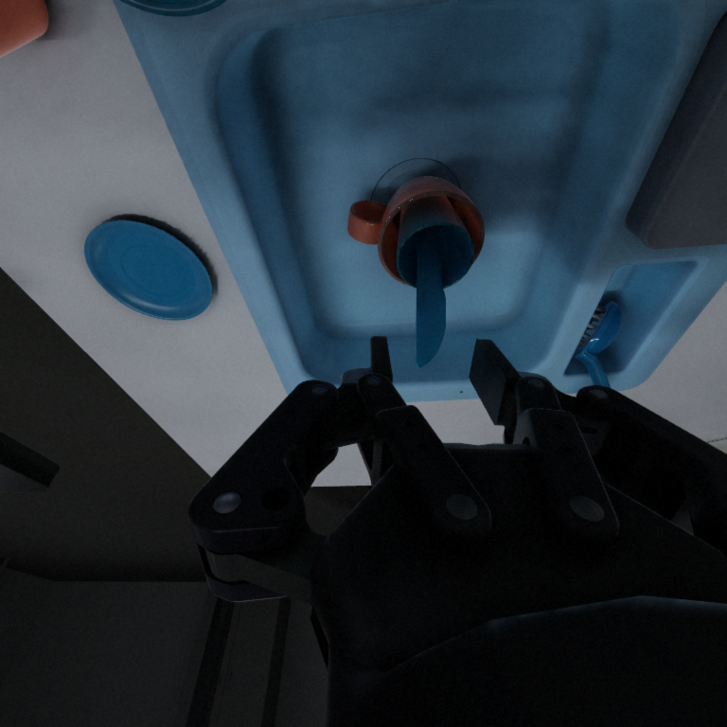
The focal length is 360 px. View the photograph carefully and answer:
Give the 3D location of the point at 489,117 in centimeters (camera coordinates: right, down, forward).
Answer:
(6.7, -13.0, 18.9)

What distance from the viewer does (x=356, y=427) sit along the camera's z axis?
120 mm

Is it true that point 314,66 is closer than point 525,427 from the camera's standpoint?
No

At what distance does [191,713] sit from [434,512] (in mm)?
593

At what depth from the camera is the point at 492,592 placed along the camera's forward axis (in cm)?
6.2

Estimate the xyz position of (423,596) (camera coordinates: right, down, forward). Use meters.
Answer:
(0.010, 0.040, 0.061)

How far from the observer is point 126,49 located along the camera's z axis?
200 millimetres

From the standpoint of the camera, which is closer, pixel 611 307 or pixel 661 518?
pixel 661 518

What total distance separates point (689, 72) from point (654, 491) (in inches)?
5.68

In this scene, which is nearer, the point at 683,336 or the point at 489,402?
the point at 489,402

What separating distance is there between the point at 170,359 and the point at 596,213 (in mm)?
403

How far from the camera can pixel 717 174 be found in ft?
0.446

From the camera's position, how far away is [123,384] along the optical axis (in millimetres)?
435

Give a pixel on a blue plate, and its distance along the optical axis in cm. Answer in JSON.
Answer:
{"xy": [158, 275], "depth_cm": 30.9}

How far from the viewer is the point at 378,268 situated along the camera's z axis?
26.1 centimetres

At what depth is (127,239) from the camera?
0.934 ft

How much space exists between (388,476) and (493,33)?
0.201 m

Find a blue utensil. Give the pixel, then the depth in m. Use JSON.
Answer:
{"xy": [434, 321], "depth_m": 0.197}

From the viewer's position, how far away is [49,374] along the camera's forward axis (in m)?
1.484
